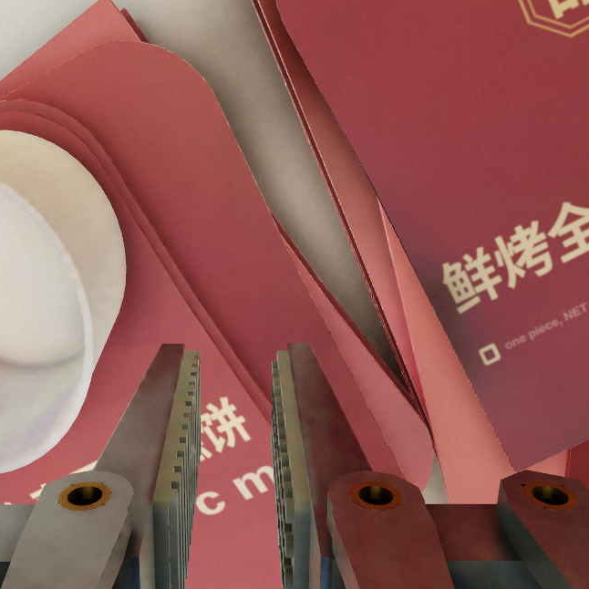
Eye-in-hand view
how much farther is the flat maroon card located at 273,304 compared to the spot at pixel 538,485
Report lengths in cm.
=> ~14.7 cm.
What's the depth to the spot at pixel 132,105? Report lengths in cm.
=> ~21.4 cm.
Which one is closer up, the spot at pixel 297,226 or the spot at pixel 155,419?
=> The spot at pixel 155,419.
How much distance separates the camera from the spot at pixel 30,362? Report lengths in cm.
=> ~24.2 cm.
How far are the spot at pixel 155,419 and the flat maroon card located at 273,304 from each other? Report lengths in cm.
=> ~12.6 cm.
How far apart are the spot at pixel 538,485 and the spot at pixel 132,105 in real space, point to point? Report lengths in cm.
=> ~16.5 cm.
